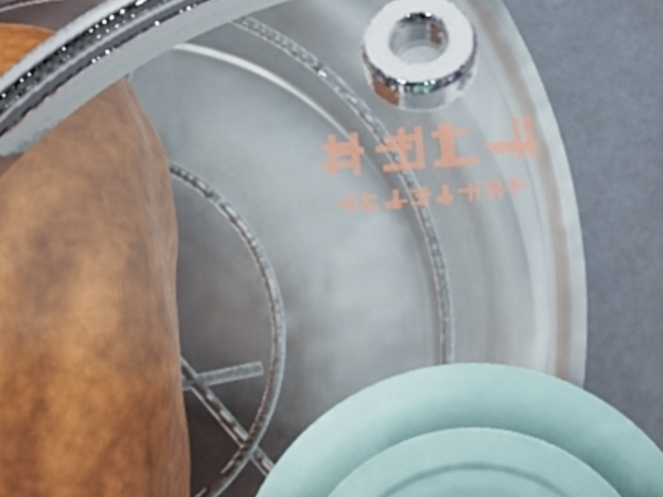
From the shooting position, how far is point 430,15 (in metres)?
0.162

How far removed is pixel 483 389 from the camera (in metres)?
0.142

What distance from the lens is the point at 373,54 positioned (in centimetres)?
16.0

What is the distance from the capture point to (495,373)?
144 millimetres

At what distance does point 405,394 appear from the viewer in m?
0.143

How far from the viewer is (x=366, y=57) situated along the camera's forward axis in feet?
0.529

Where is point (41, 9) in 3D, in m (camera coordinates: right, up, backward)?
(-0.053, 0.044, -0.269)

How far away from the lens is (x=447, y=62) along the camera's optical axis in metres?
0.159

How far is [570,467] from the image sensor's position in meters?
0.117

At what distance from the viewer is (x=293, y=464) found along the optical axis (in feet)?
0.470

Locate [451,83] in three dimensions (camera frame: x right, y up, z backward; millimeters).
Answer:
(13, 18, -159)

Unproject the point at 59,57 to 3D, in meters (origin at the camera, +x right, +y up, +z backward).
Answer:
(-0.031, 0.022, -0.169)
